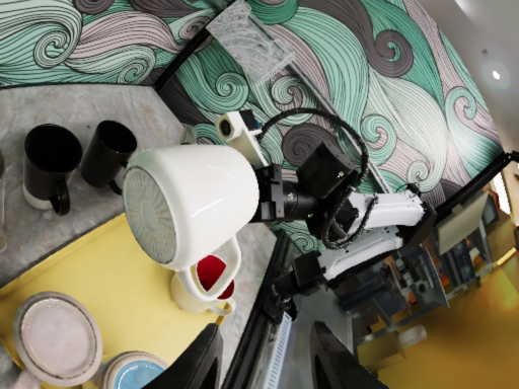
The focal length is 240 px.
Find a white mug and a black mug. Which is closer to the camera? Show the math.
White mug: at (170, 183), depth ≈ 13.3 cm
Black mug: at (108, 154), depth ≈ 31.8 cm
Comparison: 13.3 < 31.8
Closer to the camera: white mug
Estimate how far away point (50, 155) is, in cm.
26.0
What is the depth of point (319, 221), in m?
0.341
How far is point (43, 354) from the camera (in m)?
0.100
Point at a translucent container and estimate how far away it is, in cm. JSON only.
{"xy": [190, 130], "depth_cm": 67.0}
